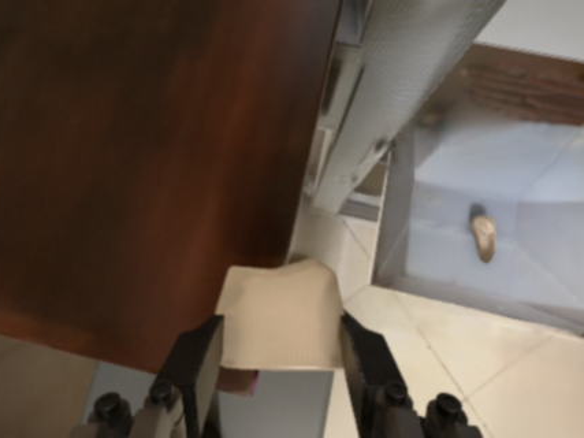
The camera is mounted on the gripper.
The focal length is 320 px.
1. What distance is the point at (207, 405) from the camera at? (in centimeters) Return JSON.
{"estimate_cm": 11.0}
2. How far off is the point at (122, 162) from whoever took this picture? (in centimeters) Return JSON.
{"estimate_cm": 21.6}
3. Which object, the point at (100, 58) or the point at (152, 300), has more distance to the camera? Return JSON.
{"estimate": "point at (100, 58)"}
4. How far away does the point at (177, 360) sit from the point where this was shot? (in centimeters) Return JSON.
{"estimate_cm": 10.6}
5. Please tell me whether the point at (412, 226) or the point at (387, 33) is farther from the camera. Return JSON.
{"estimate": "point at (412, 226)"}
